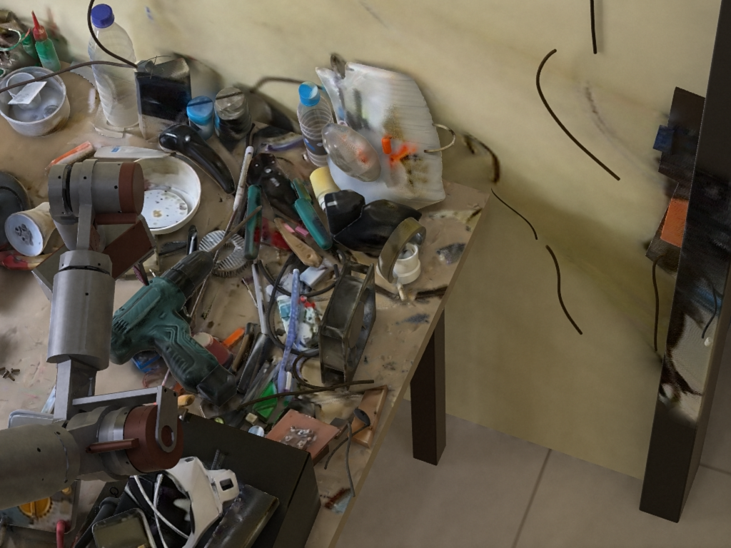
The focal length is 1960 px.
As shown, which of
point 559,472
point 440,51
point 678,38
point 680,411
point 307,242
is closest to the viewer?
point 678,38

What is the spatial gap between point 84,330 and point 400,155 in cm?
63.1

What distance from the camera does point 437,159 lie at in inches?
107.87

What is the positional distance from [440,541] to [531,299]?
510 millimetres

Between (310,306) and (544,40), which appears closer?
(544,40)

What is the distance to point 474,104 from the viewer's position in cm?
267.2

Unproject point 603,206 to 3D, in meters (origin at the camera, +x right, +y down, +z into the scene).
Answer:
(0.333, -0.094, 2.744)

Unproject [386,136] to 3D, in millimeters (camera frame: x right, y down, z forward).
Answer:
(29, -190, 2709)

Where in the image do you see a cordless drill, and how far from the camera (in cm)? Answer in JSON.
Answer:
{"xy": [142, 319], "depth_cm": 264.9}

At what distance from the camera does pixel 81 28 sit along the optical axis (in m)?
2.905

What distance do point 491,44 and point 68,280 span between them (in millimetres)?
654

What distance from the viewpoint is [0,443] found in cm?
200.9

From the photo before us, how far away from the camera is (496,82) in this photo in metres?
2.614

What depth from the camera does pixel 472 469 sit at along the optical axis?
3361 mm

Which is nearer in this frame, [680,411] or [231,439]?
[231,439]

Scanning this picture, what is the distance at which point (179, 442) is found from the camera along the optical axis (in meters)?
2.209

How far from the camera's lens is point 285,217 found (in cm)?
280.0

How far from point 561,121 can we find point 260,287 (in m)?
0.479
